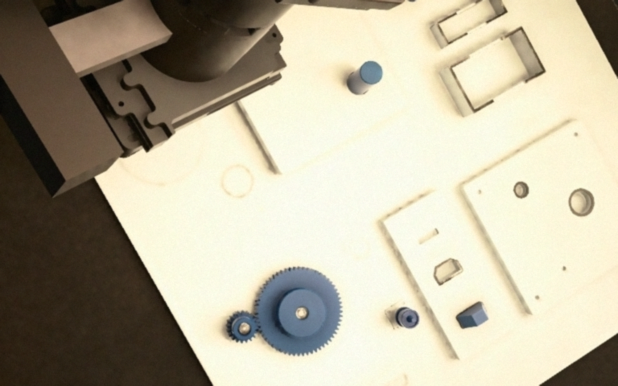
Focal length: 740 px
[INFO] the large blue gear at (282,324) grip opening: 62mm.
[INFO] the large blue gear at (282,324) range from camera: 504mm.
